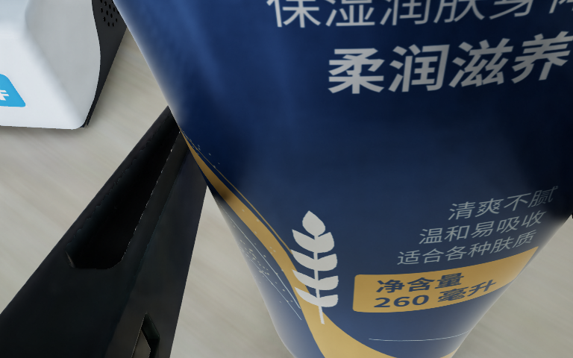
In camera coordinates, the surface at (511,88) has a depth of 6.8 centimeters.
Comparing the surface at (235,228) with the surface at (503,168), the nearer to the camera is the surface at (503,168).
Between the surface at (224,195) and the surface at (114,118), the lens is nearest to the surface at (224,195).
